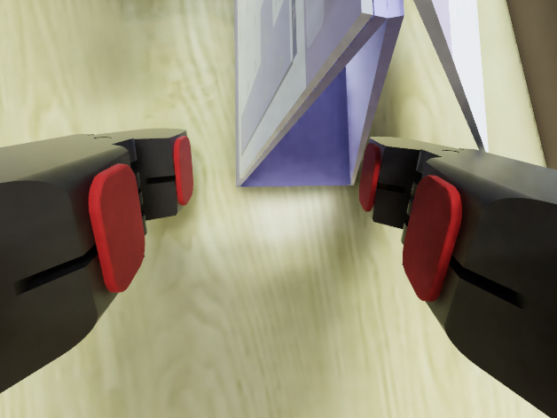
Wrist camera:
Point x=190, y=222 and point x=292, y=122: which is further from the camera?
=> point x=190, y=222
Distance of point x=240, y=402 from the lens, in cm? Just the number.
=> 19.0
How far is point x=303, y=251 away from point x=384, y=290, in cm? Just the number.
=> 6.4
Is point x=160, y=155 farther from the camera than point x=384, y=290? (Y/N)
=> N
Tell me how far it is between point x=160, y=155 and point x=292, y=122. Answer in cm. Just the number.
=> 7.2
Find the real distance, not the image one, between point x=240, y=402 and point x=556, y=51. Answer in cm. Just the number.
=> 32.6
